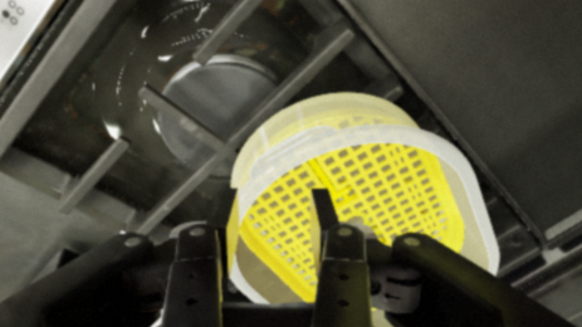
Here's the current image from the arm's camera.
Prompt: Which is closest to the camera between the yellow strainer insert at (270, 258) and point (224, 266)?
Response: point (224, 266)

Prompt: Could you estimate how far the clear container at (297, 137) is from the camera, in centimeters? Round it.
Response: 22 centimeters

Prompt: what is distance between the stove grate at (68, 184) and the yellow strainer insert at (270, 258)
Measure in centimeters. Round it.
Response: 17 centimeters

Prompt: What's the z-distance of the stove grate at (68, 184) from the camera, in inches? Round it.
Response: 12 inches

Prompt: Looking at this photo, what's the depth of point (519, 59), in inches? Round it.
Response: 12 inches

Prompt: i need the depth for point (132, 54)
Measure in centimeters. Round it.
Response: 31 centimeters

